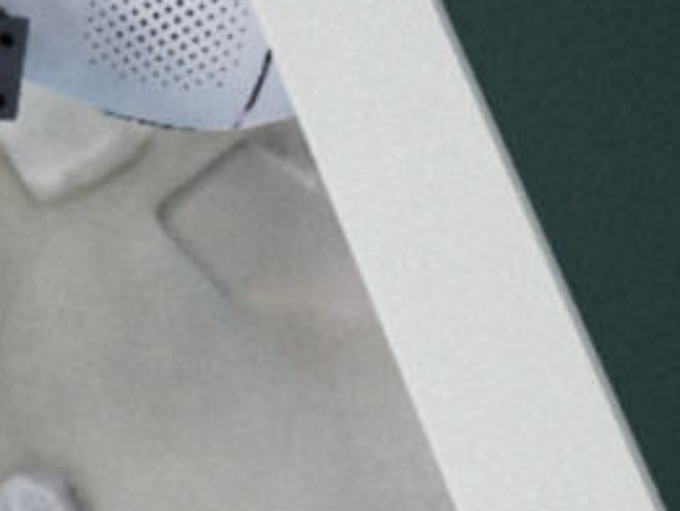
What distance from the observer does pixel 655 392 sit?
485 mm

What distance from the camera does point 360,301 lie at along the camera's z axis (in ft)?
3.392

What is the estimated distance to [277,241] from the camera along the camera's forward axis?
104.8 cm

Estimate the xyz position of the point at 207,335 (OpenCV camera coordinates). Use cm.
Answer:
(-6.0, 3.6, 104.2)

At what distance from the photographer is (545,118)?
506 mm

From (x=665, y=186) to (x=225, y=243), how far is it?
1.867ft

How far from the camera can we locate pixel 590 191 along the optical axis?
49.9 cm

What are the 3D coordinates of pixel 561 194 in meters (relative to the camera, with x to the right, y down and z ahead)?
(0.048, -0.013, 0.500)

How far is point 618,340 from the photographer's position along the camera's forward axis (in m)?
0.490

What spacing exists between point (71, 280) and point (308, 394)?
0.125 meters

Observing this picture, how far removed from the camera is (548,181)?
50.2 centimetres

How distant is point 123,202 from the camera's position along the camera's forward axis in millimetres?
1066

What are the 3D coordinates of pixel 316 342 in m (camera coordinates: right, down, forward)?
(-0.010, 0.039, 1.032)

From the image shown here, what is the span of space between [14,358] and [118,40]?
410 mm

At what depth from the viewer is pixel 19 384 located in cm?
105.1
